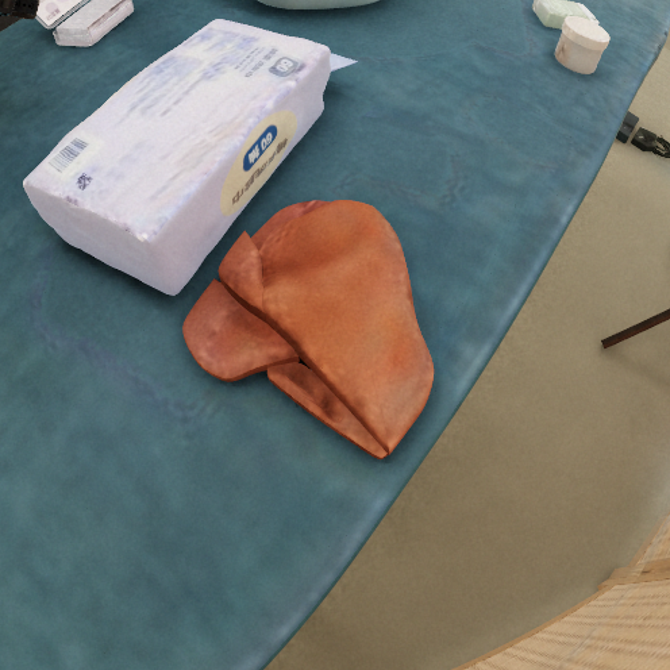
> Estimate the distance from the camera to the surface at [120, 365]. Report lengths in m. Number only.
0.286
> Could you figure out which of the white round jar seen at [565, 49] and the surface at [181, 435] is farther away?
white round jar seen at [565, 49]
> what's the real distance the orange-brown cloth seen at [359, 349] to the white round jar seen at [565, 49]
Report lengths in m. Number only.
0.421
> The light purple tissue pack seen at [224, 143] to the surface at [377, 15], how far (m)? Number only.
0.337
> Find the distance between the light purple tissue pack seen at [224, 143] and the camera. Report lengths in m. Number only.
0.275
> What depth does the camera see the surface at [253, 289] at (m)? Number only.
0.283
> what depth is the orange-brown cloth seen at [359, 349] at
Report lengths in m. Number only.
0.270
> For this image, determine the depth of the surface at [156, 215]. Report lengths in m. Number only.
0.247
